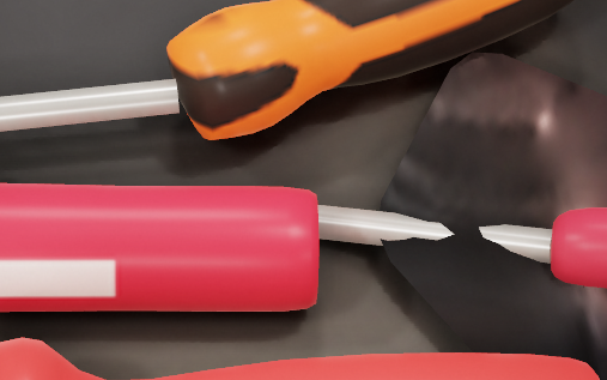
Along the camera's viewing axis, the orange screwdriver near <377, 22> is 16 inches out.
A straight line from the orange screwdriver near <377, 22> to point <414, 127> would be 1 inch long.
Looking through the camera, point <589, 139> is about 16 inches away.
